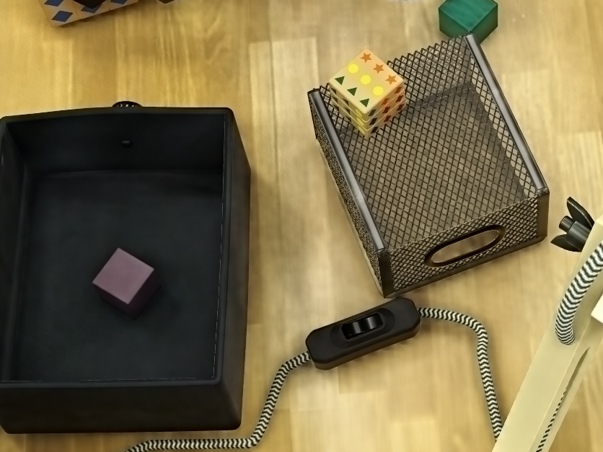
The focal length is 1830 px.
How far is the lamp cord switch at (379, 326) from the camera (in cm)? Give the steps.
Physical span ≈ 6.4 cm
Opposite edges: (309, 354), (418, 312)
Span in the image = √((418 - 309)² + (354 - 312)²) = 117 px
Depth = focal length × physical span / span in the image = 1830 × 6.4 / 117 = 100.1 cm
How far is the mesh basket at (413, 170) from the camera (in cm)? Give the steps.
Physical span ≈ 12.4 cm
Opposite edges: (391, 60), (471, 268)
Span in the image = √((471 - 391)² + (268 - 60)²) = 223 px
Depth = focal length × physical span / span in the image = 1830 × 12.4 / 223 = 101.8 cm
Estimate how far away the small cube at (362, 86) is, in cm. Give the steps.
Physical span ≈ 4.0 cm
Opposite edges: (344, 66), (390, 118)
Span in the image = √((390 - 344)² + (118 - 66)²) = 69 px
Depth = focal length × physical span / span in the image = 1830 × 4.0 / 69 = 106.1 cm
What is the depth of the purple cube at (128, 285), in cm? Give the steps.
Physical span ≈ 3.4 cm
Opposite edges: (103, 266), (150, 301)
Span in the image = √((150 - 103)² + (301 - 266)²) = 59 px
Depth = focal length × physical span / span in the image = 1830 × 3.4 / 59 = 105.5 cm
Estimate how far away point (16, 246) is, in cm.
103.4
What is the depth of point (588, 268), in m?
0.556
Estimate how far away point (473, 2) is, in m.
1.074
